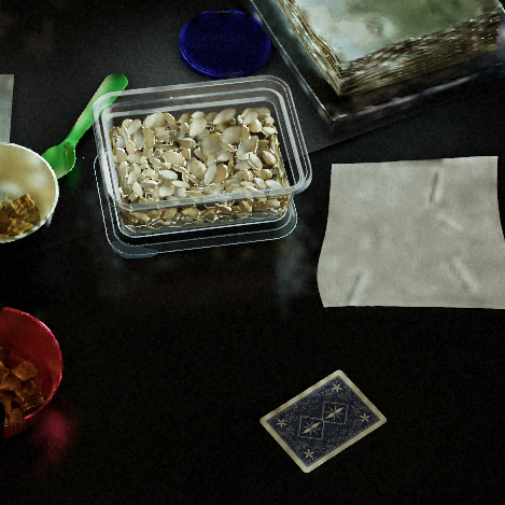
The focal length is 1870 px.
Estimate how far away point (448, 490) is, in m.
1.517
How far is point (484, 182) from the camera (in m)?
1.713
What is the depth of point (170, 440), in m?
1.552
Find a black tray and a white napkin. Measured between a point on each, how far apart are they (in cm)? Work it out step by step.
Black tray: at (351, 111), depth ≈ 172.5 cm
White napkin: at (400, 229), depth ≈ 168.2 cm
Difference in the image plane ≈ 11.4 cm
Depth difference = 172.5 - 168.2 = 4.3 cm
Straight-line distance = sqrt(difference in the image plane^2 + depth difference^2) = sqrt(11.4^2 + 4.3^2) = 12.2 cm
